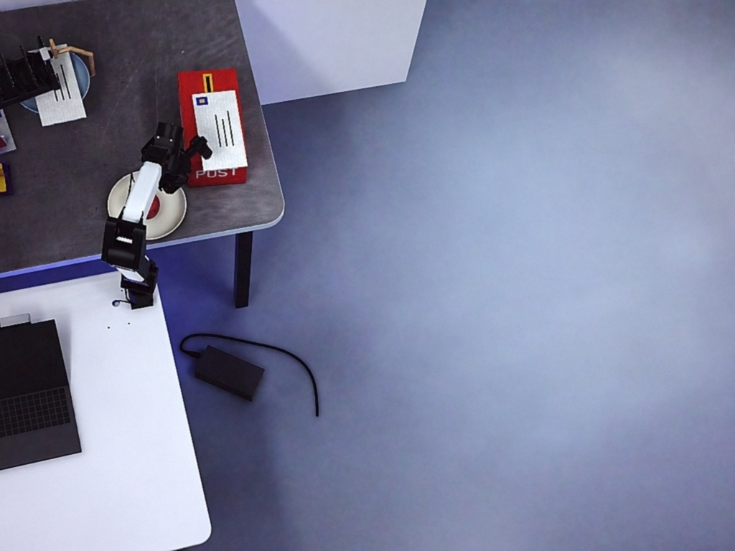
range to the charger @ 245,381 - 12.7 ft
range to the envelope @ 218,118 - 10.7 ft
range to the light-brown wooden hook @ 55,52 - 10.3 ft
